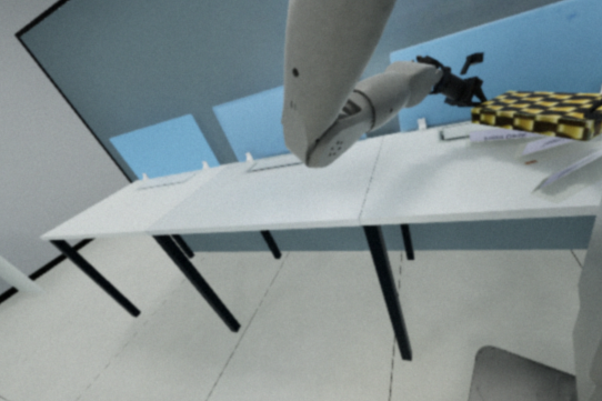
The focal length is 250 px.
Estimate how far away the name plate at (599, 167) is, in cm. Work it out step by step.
Physical size ≈ 5.7 cm
Edges: (572, 163), (585, 187)
Apparent size = √((585 − 572)² + (187 − 163)²) = 27 px
Depth = focal length × physical size ÷ apparent size = 250 × 5.7 ÷ 27 = 52.8 cm
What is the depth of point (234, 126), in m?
1.322
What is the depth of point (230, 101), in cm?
125.7
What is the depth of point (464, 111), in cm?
98.8
